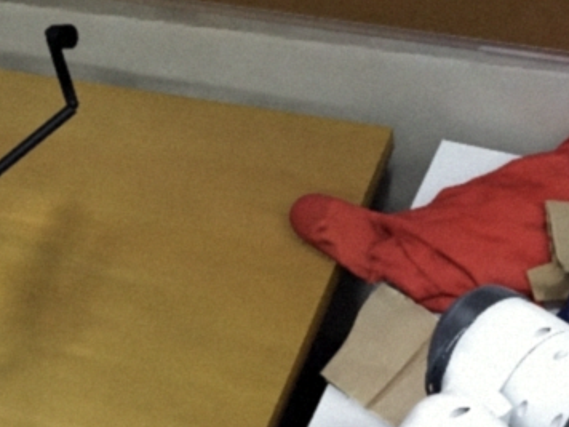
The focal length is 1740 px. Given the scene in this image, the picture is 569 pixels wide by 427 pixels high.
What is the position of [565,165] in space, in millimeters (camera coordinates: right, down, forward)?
(394, -67, 2481)

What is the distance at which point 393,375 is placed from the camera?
230.4 centimetres

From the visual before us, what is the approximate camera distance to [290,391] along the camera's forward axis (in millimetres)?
2316

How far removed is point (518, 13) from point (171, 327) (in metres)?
0.631

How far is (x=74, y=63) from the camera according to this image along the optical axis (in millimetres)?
2836

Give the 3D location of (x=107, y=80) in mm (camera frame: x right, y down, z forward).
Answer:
(-287, -216, 2838)

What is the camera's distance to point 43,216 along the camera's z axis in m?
2.533

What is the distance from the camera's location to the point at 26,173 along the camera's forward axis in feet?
8.516

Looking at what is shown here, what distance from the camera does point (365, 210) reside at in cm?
242.3

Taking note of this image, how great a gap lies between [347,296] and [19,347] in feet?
2.688

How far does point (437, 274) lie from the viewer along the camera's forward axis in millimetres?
2327

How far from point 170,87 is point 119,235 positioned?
386mm

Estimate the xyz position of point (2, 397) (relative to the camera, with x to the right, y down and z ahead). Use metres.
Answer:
(-0.380, 0.247, 2.322)

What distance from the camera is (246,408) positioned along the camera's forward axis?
2.266m

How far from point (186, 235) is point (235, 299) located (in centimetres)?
14.3

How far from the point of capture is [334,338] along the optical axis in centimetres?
315.2
